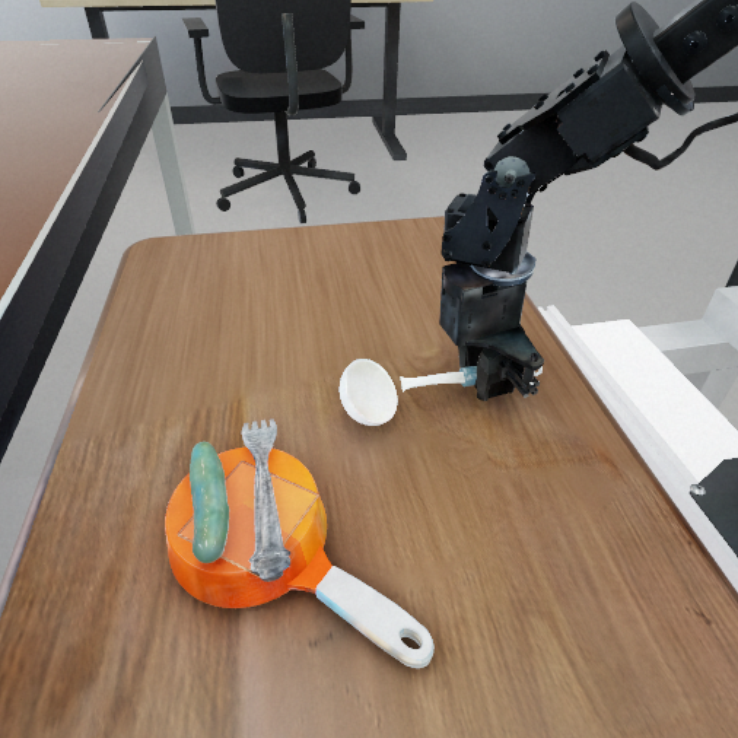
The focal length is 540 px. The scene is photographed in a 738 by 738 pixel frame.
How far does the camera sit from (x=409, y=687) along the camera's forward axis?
0.880 feet

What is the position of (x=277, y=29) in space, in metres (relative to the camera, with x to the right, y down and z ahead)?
(-0.314, -1.165, 1.794)

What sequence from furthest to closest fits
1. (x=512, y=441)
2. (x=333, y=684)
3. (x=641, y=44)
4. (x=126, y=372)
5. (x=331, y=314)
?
(x=331, y=314) > (x=126, y=372) > (x=512, y=441) > (x=333, y=684) > (x=641, y=44)

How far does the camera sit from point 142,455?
0.367 meters

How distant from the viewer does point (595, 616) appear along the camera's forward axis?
29.5 centimetres

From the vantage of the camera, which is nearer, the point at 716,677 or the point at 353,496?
the point at 716,677

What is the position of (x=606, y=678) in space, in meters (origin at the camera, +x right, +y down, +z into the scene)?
(0.114, 0.148, 0.273)

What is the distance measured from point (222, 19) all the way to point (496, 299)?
1859mm

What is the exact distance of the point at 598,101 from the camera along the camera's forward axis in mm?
225

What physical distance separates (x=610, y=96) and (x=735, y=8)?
2.08 inches

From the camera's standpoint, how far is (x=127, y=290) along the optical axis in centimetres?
51.3

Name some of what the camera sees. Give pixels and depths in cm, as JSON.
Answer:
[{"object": "orange pot", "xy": [387, 629], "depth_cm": 27.5}, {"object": "white ladle", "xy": [356, 390], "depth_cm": 38.2}, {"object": "grey fork", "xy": [267, 544], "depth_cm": 28.3}, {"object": "green cucumber", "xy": [216, 496], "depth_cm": 29.0}]

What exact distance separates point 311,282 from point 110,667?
0.353 metres

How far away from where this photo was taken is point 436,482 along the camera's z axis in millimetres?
356

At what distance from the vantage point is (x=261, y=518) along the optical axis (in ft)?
0.968

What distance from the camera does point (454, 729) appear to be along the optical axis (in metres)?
0.256

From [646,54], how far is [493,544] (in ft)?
0.845

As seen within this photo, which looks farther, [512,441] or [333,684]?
[512,441]
